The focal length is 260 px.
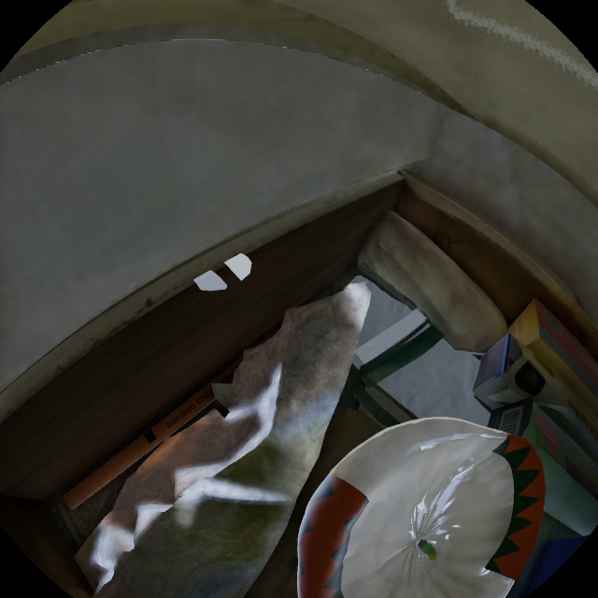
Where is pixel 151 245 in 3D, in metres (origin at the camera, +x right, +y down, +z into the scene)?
(-0.041, -0.015, 0.063)

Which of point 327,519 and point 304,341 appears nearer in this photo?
point 327,519

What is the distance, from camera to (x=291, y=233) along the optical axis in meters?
0.130

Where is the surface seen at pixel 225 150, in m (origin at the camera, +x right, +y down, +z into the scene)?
(-0.021, -0.042, 0.062)

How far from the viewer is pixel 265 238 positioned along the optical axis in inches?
4.76

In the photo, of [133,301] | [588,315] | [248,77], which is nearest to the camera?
[248,77]

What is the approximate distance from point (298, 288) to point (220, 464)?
12.5cm

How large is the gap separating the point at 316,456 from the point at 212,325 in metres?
0.092

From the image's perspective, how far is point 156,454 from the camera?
11.5cm

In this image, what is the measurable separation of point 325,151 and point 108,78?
8.7 centimetres

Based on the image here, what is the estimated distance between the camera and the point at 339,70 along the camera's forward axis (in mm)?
68

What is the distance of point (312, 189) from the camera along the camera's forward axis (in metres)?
0.107

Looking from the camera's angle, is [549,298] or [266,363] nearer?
[266,363]

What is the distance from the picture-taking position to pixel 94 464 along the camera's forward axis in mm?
100

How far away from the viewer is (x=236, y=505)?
94 millimetres

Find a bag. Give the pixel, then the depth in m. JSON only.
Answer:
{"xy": [448, 297], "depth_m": 0.198}

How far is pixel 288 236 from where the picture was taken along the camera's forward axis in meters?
0.131

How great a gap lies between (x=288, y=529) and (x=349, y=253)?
213mm

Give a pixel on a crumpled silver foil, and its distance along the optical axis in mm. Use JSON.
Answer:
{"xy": [247, 465], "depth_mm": 96}
